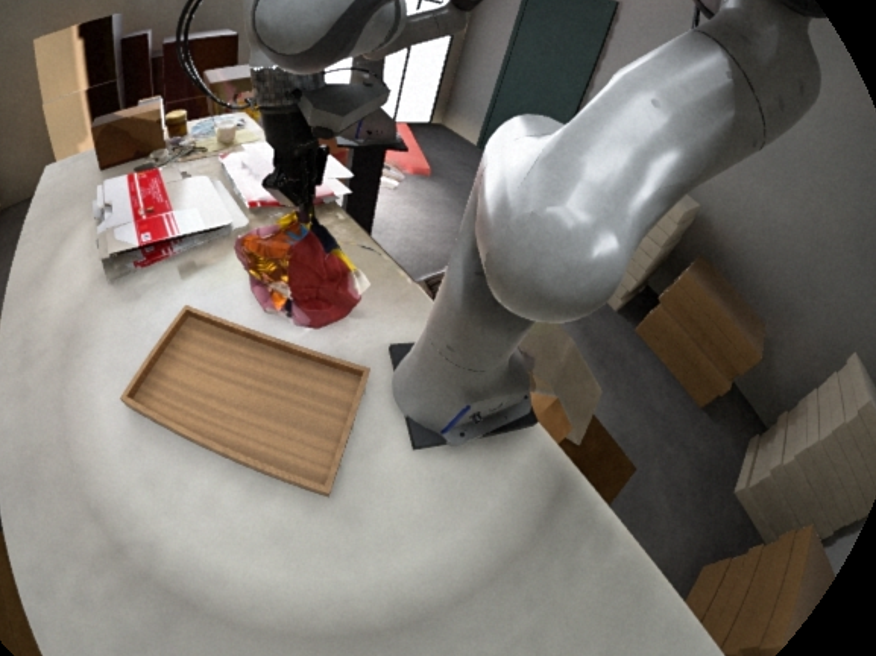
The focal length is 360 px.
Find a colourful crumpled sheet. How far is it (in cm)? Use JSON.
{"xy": [292, 264], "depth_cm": 50.3}
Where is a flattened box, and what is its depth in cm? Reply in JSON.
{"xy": [181, 207], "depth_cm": 65.5}
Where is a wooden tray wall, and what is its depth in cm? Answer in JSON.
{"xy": [135, 381], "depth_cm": 40.8}
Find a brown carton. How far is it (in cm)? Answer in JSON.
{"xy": [144, 126], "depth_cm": 79.4}
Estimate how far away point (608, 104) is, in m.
0.18
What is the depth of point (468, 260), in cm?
34.6
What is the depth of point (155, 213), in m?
0.61
